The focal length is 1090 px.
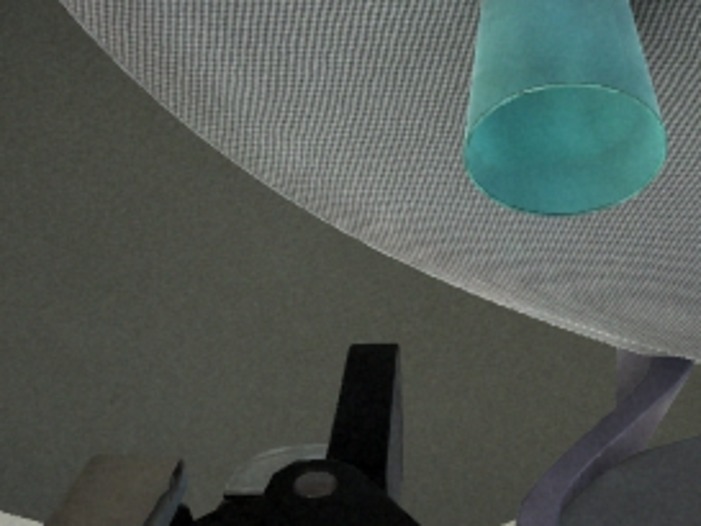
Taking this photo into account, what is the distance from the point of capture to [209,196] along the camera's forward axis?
1.143 metres

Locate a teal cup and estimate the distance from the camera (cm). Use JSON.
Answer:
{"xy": [561, 16], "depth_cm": 25.1}

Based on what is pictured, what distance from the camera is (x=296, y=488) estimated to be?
0.116m

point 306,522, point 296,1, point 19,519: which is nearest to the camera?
point 306,522

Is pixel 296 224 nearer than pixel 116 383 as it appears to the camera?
Yes

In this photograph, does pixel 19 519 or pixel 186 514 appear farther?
pixel 19 519

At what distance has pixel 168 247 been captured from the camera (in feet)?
4.011

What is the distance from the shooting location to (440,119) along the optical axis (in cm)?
34.2

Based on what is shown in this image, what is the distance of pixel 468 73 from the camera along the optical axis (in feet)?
1.067

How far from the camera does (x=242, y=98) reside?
343mm

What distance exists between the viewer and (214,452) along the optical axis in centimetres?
164.2

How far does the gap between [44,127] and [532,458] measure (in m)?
0.877

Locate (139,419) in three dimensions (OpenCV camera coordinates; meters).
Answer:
(-0.295, 0.221, 1.566)

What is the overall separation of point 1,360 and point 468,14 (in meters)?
1.256

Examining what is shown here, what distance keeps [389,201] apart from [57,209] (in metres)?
0.862

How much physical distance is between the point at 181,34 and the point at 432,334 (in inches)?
40.71

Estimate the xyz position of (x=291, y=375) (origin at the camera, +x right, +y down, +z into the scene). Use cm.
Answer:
(-7.6, 14.8, 144.0)

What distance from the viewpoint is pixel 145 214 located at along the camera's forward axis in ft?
3.857
